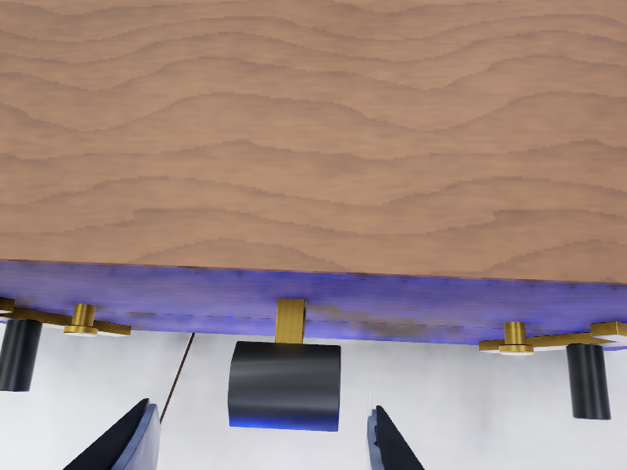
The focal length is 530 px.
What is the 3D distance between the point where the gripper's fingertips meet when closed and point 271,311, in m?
0.031

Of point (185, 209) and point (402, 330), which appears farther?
point (402, 330)

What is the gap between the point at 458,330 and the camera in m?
0.150

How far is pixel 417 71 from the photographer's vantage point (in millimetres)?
102

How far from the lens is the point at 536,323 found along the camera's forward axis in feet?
0.430

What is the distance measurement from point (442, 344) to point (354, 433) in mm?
42

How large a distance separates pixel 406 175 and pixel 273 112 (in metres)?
0.028

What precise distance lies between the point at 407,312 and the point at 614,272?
0.046 meters

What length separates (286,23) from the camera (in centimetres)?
10.6

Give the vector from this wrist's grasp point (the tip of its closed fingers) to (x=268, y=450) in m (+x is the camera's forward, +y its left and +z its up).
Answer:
(0.066, 0.005, -0.032)

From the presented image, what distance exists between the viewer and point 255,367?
105mm

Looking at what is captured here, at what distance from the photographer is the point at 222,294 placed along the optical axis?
11.3 cm

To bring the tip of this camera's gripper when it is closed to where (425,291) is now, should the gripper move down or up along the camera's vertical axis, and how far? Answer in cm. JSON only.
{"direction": "up", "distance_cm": 2.8}

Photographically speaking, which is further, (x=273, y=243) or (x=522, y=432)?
(x=522, y=432)

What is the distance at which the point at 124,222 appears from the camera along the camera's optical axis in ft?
0.308

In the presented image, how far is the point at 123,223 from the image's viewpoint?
0.094 meters

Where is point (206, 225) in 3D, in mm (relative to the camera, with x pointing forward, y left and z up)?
(93, 19, 2)

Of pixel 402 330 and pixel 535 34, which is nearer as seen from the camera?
pixel 535 34

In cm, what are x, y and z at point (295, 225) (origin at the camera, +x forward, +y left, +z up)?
(9.3, 0.3, 0.2)

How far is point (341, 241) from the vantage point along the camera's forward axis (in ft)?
0.301

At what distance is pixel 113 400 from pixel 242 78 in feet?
0.420

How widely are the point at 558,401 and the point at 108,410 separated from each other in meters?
0.151

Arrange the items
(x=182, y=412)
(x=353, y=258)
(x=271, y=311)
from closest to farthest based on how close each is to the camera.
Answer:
1. (x=353, y=258)
2. (x=271, y=311)
3. (x=182, y=412)

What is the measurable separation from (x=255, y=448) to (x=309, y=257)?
10.8cm

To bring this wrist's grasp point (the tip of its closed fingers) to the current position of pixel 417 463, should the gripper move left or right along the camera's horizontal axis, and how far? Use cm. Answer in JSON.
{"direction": "right", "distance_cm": 2.8}

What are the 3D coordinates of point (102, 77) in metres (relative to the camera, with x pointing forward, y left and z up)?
(0.103, 0.041, 0.031)

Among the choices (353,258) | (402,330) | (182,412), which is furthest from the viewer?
(182,412)
